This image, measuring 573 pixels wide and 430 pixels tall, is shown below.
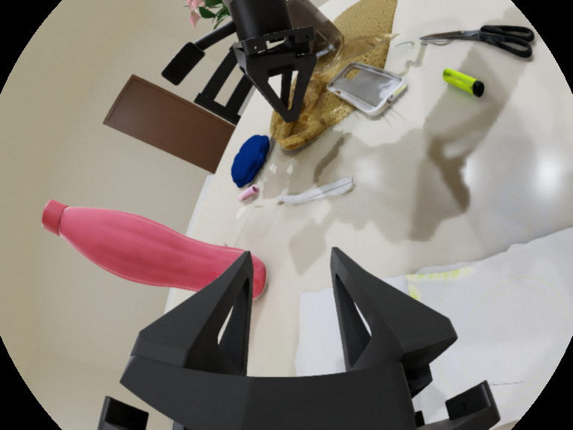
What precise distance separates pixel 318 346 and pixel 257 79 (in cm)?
26.2

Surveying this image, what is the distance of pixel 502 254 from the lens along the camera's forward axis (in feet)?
0.306

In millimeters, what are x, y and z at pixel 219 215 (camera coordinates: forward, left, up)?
(507, 164, -1)

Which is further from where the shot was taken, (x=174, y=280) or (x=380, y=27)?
(x=380, y=27)

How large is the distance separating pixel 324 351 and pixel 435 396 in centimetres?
11.5

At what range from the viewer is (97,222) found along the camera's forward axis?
6.22 inches

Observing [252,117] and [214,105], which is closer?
[252,117]

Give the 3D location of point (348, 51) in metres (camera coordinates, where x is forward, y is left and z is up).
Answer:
(0.329, -0.123, 0.328)

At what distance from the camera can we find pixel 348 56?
0.320 m

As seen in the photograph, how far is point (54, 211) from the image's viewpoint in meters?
0.129

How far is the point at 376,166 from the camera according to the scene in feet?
0.698

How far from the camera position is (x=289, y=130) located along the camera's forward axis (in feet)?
1.145

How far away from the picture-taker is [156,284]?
20.7 centimetres

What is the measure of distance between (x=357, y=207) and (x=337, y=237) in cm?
3.8

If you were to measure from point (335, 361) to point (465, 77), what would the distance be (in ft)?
1.011

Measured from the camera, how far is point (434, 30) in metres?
0.179
